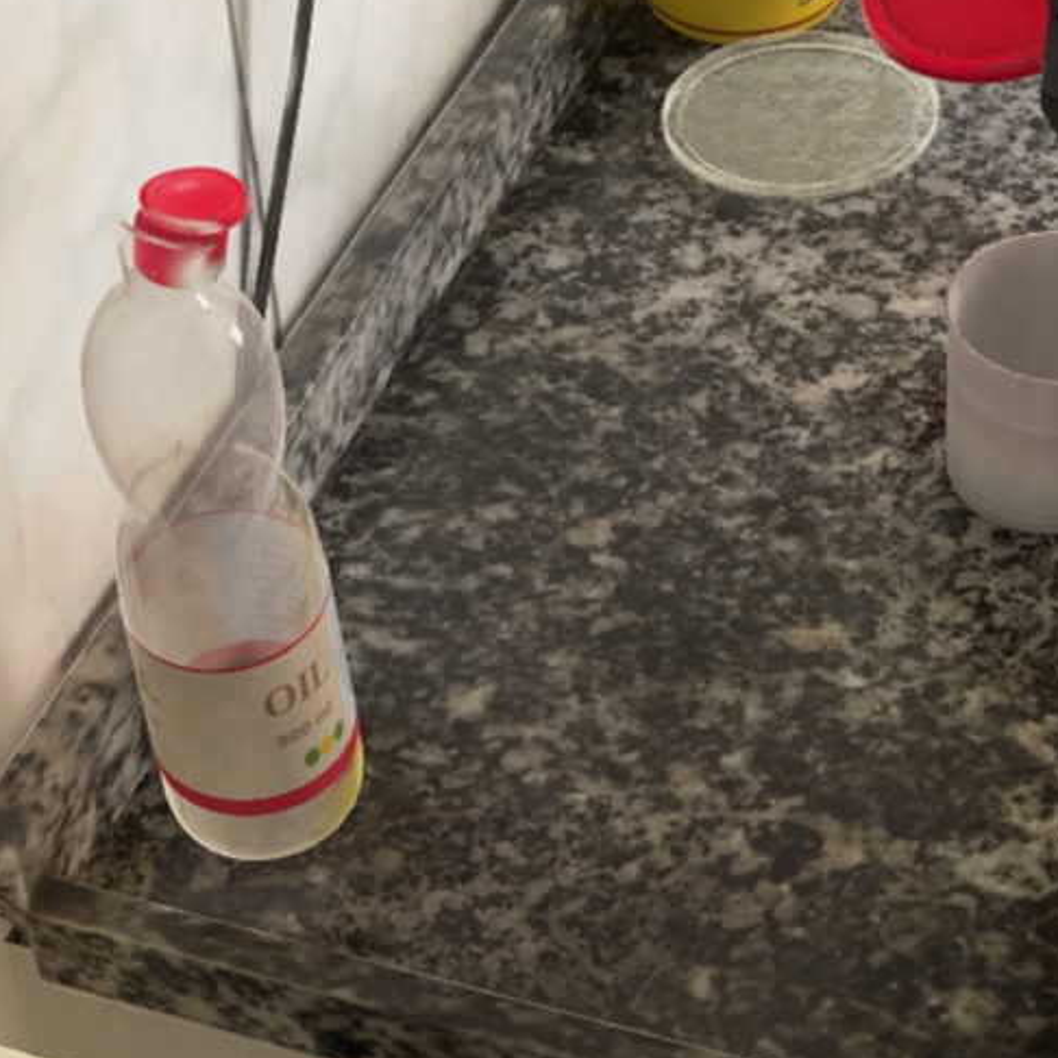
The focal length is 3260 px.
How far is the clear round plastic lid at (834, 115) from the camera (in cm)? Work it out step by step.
Physical size ≈ 13.2 cm
Edge pixels: (661, 115), (938, 115)
Apparent size = 938 - 661 = 277 px
Distance = focal length × physical size / apparent size = 3260 × 13.2 / 277 = 155.4 cm
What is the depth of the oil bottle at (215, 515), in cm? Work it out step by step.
Physical size ≈ 6.9 cm
Edge pixels: (115, 537), (302, 496)
Apparent size = √((302 - 115)² + (537 - 496)²) = 191 px
Distance = focal length × physical size / apparent size = 3260 × 6.9 / 191 = 117.8 cm
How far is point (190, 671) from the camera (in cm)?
117.9
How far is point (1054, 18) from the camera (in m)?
1.199
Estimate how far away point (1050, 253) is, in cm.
135.1
